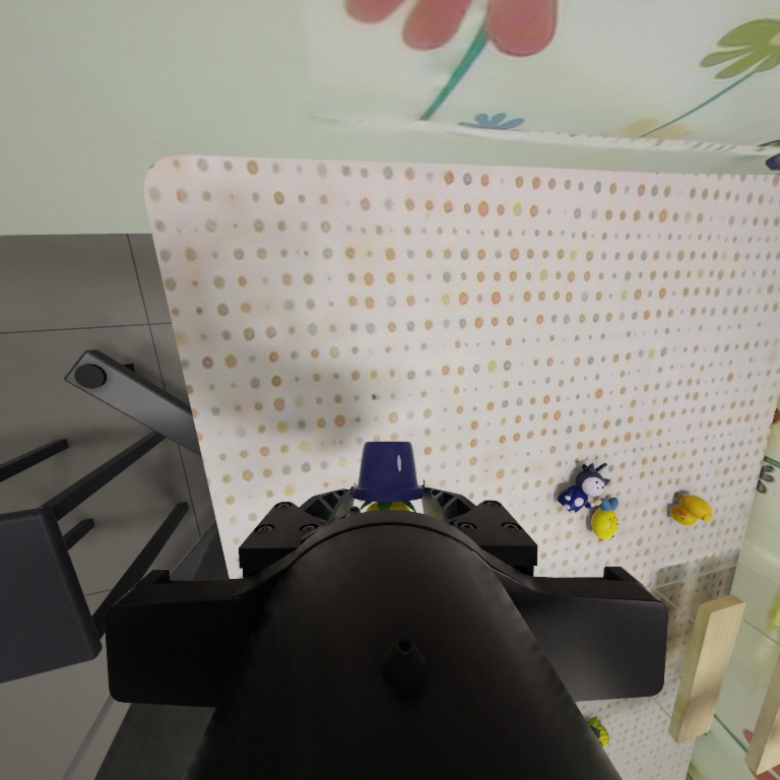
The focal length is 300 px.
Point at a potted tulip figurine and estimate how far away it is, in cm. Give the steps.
Pixel: (400, 484)
Endpoints: (359, 476), (416, 476)
Apparent span = 416 − 359 = 57 px
Real span ≈ 3.1 cm
Depth = focal length × real span / apparent span = 300 × 3.1 / 57 = 16.3 cm
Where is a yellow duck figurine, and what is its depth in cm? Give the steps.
Pixel: (680, 514)
Endpoints: (691, 494), (691, 525)
Apparent span = 525 − 494 = 31 px
Real span ≈ 3.4 cm
Depth = focal length × real span / apparent span = 300 × 3.4 / 31 = 32.9 cm
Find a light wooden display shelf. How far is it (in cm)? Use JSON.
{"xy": [692, 705], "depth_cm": 36.1}
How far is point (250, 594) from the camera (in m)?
0.075
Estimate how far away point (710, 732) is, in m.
0.486
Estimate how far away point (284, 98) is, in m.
0.199
